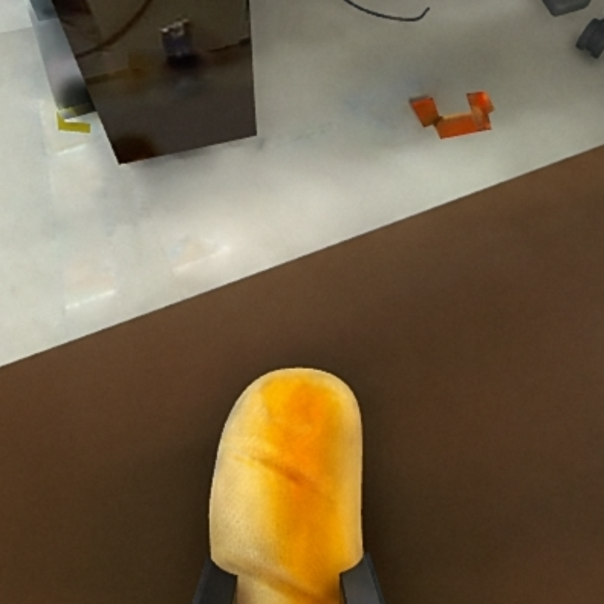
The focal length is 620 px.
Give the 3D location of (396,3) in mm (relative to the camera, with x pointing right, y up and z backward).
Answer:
(199, 628, -1360)

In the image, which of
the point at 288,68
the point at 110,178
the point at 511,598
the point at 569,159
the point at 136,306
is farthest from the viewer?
the point at 288,68

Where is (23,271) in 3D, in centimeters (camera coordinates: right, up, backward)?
(-49.2, 5.3, -109.1)

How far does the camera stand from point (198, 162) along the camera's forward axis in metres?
1.190

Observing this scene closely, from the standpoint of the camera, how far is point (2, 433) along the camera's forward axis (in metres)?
0.163

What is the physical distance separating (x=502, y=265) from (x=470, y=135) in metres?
1.120

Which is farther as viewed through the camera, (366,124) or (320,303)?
(366,124)

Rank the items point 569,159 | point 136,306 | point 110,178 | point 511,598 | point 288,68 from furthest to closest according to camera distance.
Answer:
point 288,68 → point 110,178 → point 136,306 → point 569,159 → point 511,598

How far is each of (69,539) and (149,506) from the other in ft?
0.069

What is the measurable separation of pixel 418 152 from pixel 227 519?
1.163 meters

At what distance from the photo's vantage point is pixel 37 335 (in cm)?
104.5

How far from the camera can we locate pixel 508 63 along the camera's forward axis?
4.278 ft

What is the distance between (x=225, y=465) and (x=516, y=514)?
7.9 cm

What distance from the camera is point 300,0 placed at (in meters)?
1.357

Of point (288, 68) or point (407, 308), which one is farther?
point (288, 68)

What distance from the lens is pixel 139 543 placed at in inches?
6.00

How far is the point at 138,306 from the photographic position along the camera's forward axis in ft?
3.515

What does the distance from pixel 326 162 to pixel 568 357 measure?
1.059 m

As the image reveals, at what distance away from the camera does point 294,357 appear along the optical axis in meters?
0.174

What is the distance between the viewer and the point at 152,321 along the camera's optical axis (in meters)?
0.178

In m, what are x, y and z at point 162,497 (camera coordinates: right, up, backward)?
(-0.036, -0.051, -0.157)

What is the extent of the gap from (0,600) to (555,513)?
0.140m

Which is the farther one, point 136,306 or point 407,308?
point 136,306
